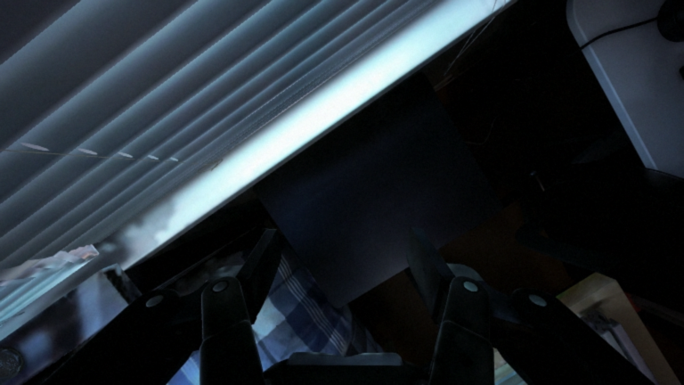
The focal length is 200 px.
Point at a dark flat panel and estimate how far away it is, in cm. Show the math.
Location: (344, 221)
Edge pixels: (295, 251), (463, 139)
Span in the image = √((463 - 295)² + (251 - 139)²) = 202 px
True span ≈ 47.9 cm
Distance = focal length × true span / span in the image = 200 × 47.9 / 202 = 47.4 cm
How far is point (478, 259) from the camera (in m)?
1.185
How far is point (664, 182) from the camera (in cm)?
35.5
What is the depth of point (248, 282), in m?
0.078
